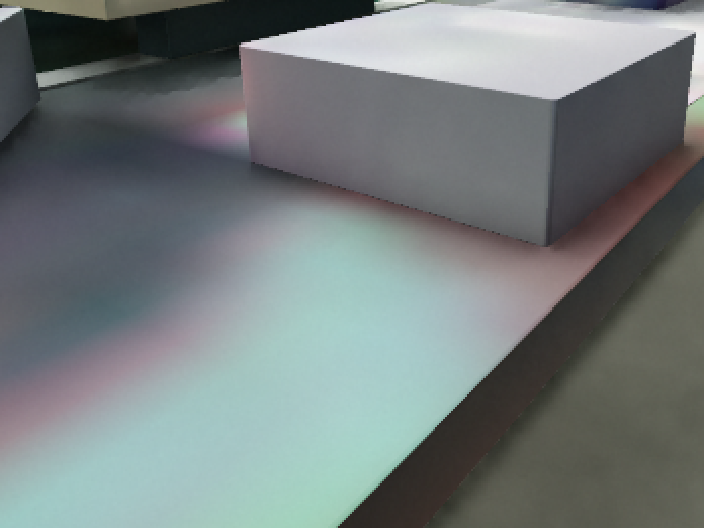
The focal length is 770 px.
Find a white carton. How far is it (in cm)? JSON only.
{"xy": [350, 98], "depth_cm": 33.5}
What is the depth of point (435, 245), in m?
0.30
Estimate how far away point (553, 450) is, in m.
1.22
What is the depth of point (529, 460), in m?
1.20
